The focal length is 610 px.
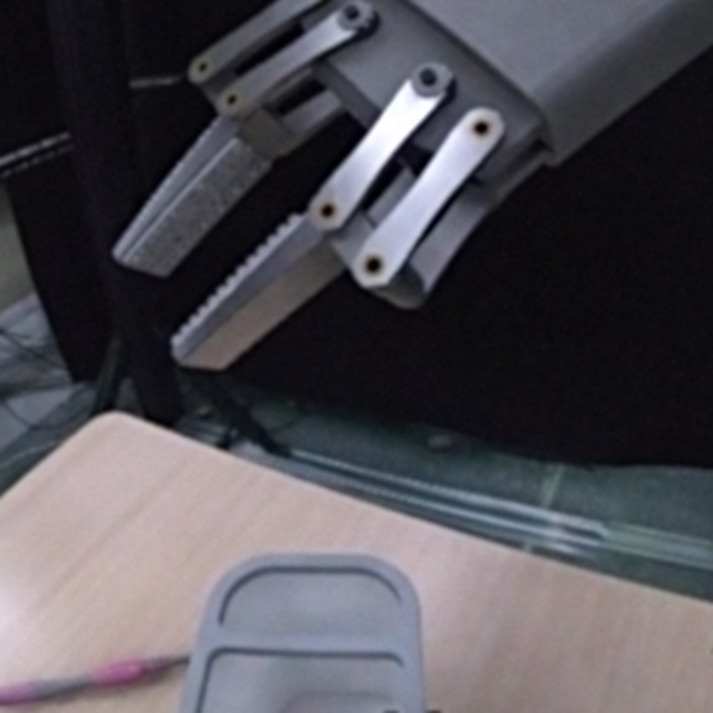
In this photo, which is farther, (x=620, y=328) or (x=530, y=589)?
(x=620, y=328)

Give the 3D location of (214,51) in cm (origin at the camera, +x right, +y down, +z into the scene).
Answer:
(-4.6, -9.8, 17.5)

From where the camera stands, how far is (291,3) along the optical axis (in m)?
0.17

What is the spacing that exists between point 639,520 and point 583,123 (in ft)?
3.80

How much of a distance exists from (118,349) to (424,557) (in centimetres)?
105.8

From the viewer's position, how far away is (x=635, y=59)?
132 mm

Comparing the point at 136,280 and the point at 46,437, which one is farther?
the point at 46,437

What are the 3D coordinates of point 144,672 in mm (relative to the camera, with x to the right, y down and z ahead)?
(-128, 184, 311)

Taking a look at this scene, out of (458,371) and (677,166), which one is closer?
(677,166)

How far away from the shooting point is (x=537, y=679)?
0.984 feet

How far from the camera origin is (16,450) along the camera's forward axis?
145.1 cm

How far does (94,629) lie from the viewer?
34.8 centimetres

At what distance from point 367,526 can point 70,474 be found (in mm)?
265

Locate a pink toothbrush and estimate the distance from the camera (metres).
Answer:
(123, 674), 0.308 metres

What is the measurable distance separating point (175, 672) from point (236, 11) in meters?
1.43

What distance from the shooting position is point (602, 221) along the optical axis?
1.15m

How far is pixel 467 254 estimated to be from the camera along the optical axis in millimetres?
1345

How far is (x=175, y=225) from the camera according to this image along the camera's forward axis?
0.19m
